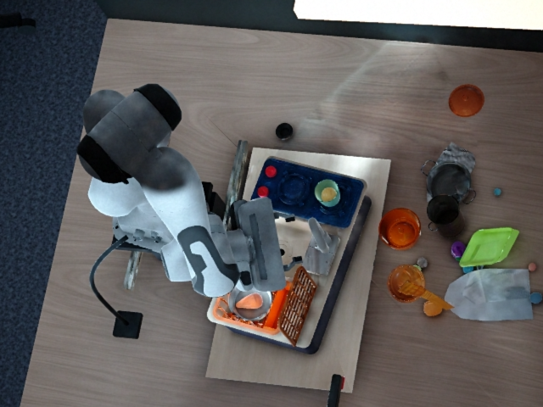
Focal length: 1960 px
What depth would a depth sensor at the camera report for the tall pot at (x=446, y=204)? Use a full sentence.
The tall pot at (x=446, y=204) appears at a camera distance of 4.28 m.
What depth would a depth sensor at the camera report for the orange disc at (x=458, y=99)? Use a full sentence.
The orange disc at (x=458, y=99) appears at a camera distance of 4.39 m.
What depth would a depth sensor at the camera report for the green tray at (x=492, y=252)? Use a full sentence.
The green tray at (x=492, y=252) appears at a camera distance of 4.22 m.
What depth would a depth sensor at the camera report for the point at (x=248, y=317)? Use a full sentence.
The point at (x=248, y=317) appears at a camera distance of 4.25 m.
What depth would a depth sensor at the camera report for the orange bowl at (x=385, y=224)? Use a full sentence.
The orange bowl at (x=385, y=224) appears at a camera distance of 4.32 m.
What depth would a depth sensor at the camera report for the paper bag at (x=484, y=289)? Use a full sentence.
The paper bag at (x=484, y=289) appears at a camera distance of 4.22 m.
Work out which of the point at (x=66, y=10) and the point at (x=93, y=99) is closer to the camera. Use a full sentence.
Of the point at (x=66, y=10) and the point at (x=93, y=99), nearest the camera position is the point at (x=93, y=99).
